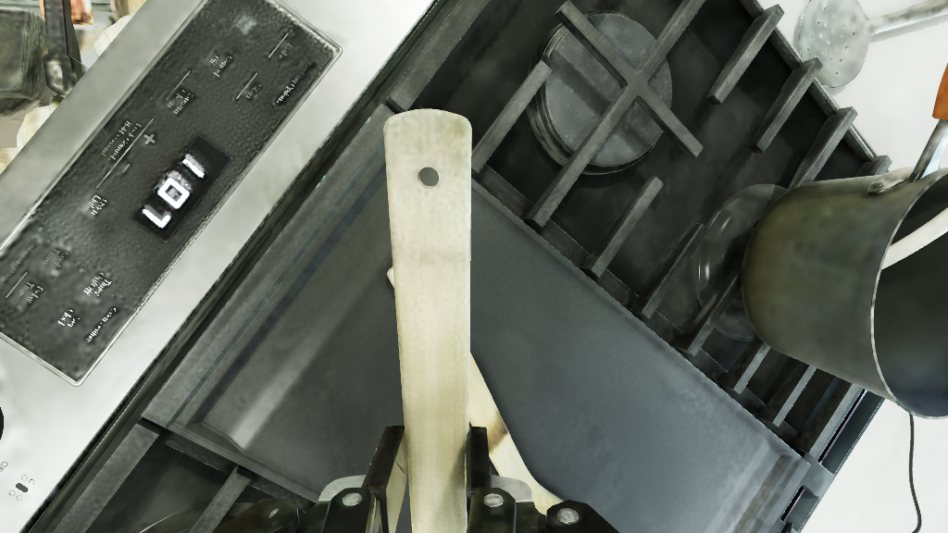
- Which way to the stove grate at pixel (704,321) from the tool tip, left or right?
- right
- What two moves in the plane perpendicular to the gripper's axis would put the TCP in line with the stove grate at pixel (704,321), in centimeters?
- right 20.1 centimetres and down 2.5 centimetres
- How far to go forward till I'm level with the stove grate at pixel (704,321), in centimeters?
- roughly 23.3 centimetres
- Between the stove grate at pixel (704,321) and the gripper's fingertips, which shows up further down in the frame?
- the gripper's fingertips
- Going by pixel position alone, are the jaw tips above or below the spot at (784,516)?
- above
